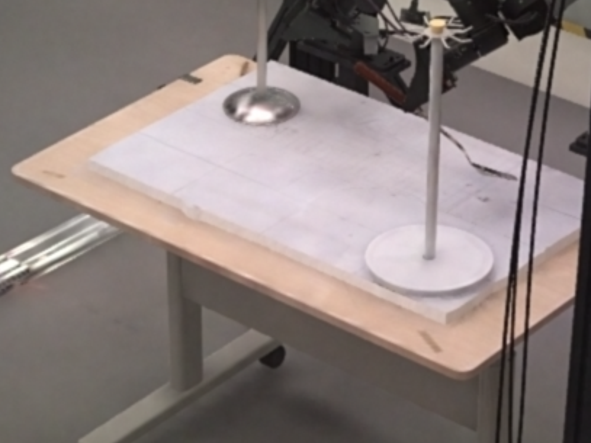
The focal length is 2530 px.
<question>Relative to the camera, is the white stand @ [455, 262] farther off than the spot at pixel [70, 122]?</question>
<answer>no</answer>
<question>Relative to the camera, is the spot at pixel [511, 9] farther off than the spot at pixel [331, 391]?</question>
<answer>no</answer>
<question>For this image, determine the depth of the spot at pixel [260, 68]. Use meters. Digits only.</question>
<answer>4.53</answer>
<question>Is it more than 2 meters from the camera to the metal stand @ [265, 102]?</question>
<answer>yes</answer>
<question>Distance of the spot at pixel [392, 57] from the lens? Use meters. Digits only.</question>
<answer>4.67</answer>
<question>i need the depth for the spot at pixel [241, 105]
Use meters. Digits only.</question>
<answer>4.55</answer>
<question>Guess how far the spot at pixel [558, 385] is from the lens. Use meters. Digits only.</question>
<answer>4.97</answer>
